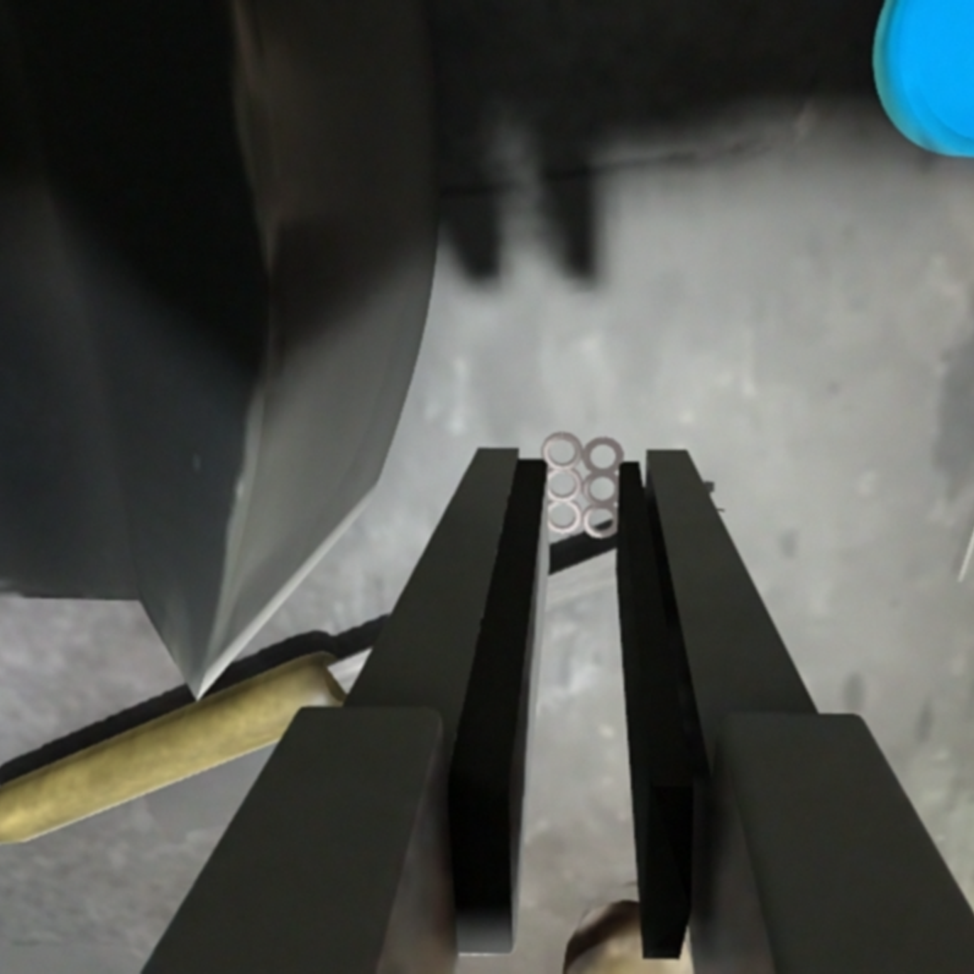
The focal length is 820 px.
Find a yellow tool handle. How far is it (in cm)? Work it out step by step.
Pixel: (127, 777)
Edges: (165, 715), (191, 775)
Apparent span = √((191 - 165)² + (775 - 715)²) = 65 px
Physical span ≈ 1.2 cm
Depth = focal length × physical span / apparent span = 820 × 1.2 / 65 = 15.1 cm
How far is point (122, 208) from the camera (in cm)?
9.2
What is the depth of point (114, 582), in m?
0.129
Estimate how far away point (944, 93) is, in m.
0.113
